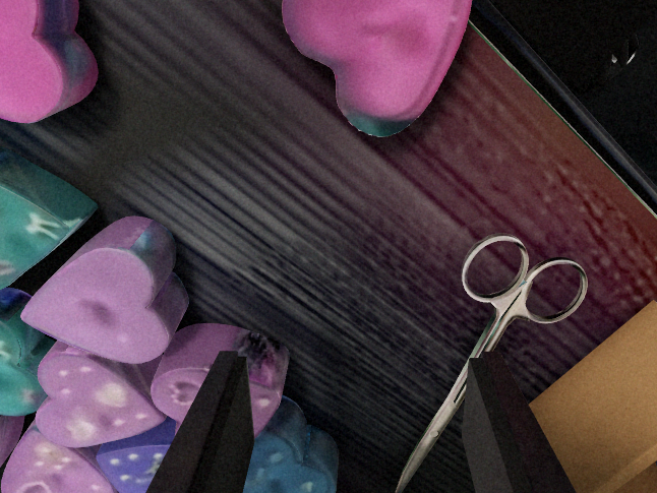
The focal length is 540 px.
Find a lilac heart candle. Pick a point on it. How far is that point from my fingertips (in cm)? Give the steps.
Where the fingertips would meet: at (359, 397), depth ~ 12.4 cm
Lilac heart candle: at (132, 267), depth ~ 15.2 cm
Forward = object depth - fingertip depth = 15.2 - 12.4 = 2.8 cm
Right of the fingertips ~ -6.4 cm
Down from the fingertips ~ -2.8 cm
Total distance = sqrt(forward**2 + right**2 + down**2) = sqrt(2.8**2 + (-6.4)**2 + (-2.8)**2) = 7.5 cm
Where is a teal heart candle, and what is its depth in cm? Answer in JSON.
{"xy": [0, 224], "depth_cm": 15.1}
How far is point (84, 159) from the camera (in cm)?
16.4
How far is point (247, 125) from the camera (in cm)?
16.1
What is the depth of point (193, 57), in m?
0.153
